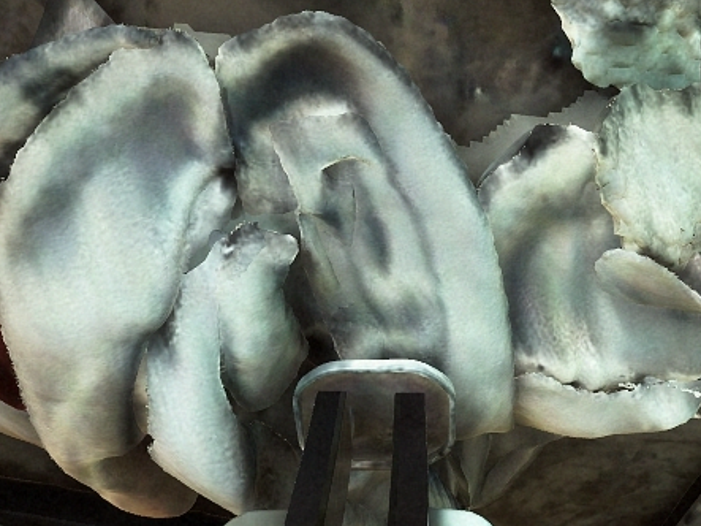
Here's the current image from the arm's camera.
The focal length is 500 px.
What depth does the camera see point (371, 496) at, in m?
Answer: 0.161 meters.
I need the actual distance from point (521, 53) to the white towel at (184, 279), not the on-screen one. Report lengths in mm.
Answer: 115 millimeters.
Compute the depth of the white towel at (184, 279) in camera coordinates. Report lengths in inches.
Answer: 5.0 inches.
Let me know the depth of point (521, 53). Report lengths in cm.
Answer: 14.2 centimeters.
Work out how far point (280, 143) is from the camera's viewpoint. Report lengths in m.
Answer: 0.122 meters.
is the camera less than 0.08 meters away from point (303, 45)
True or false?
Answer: False.
